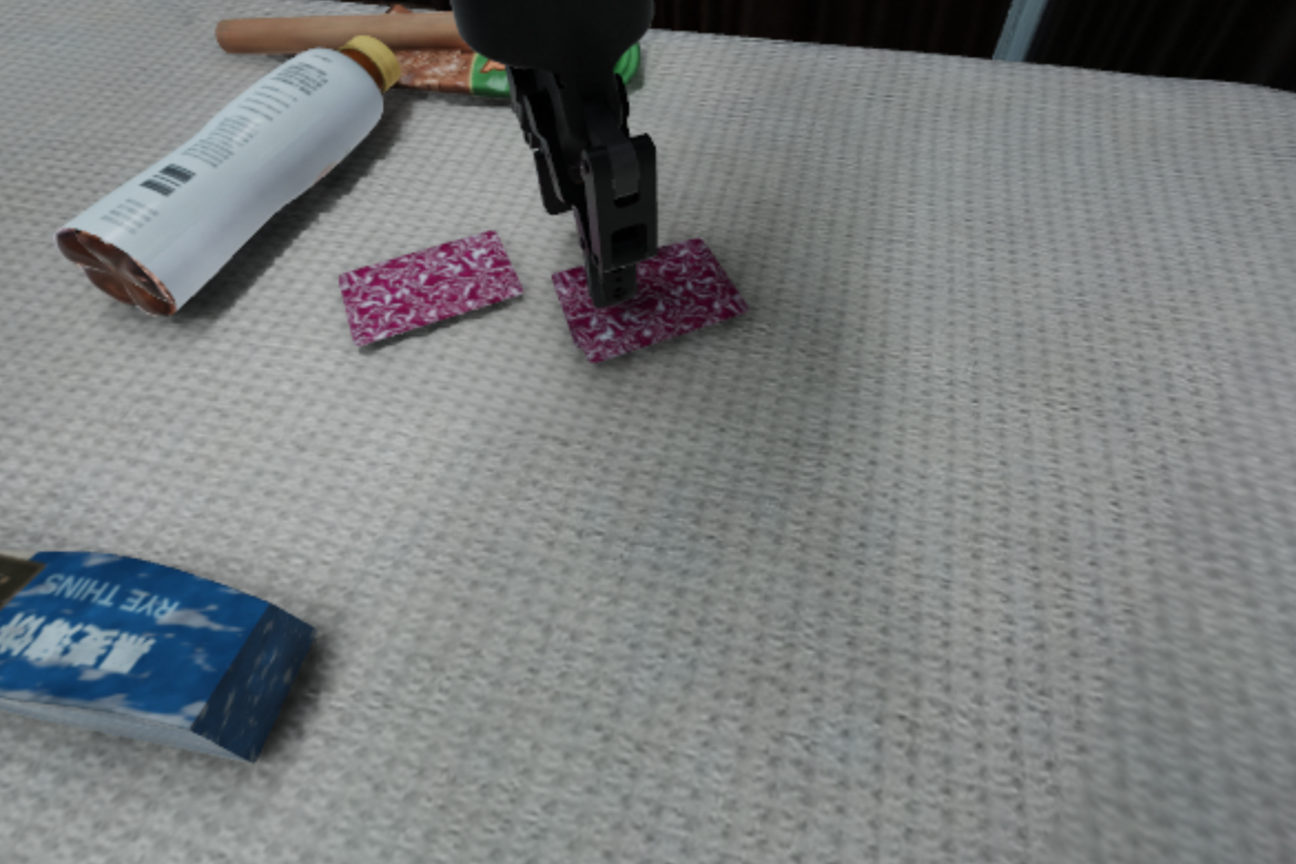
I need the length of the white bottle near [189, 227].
19.4 cm.
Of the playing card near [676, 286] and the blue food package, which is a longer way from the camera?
The playing card.
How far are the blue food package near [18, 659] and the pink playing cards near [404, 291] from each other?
20.9 cm.
